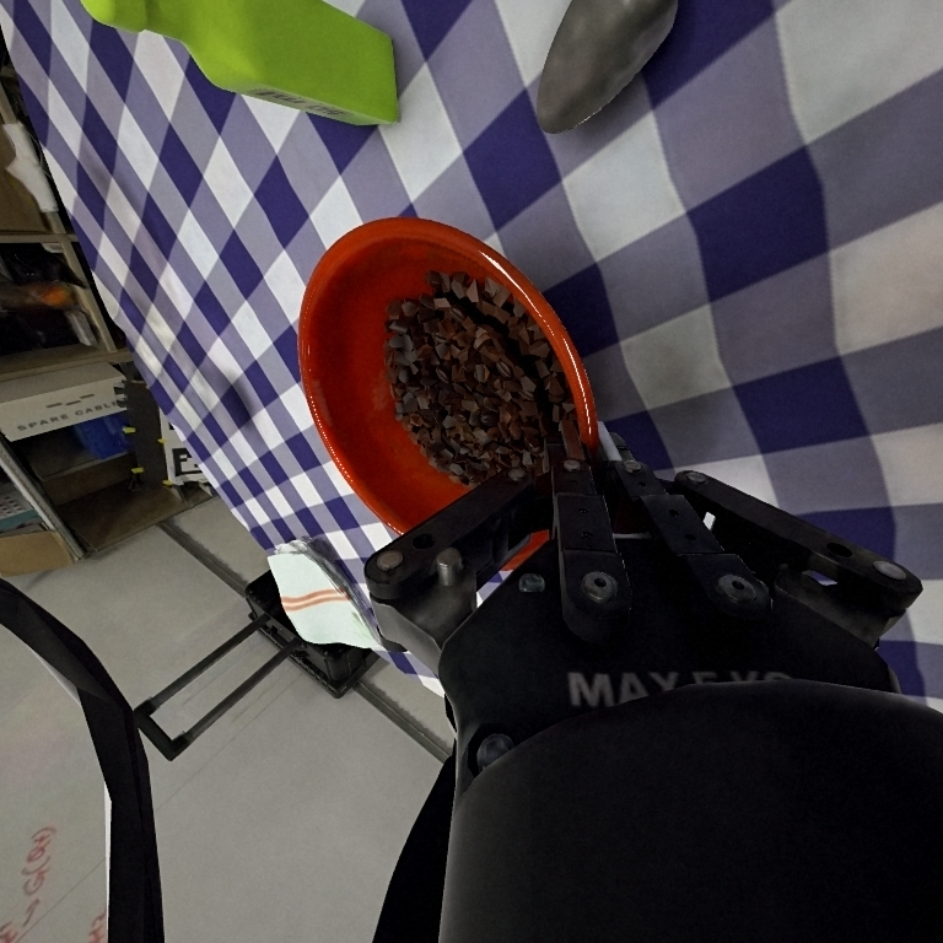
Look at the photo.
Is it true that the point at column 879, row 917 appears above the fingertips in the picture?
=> No.
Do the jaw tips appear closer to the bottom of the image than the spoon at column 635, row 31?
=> Yes.
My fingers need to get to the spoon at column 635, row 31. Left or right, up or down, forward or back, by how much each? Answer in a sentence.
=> For the jaws to reach the spoon, they need to travel 1.8cm right, 14.4cm up and 6.2cm forward.
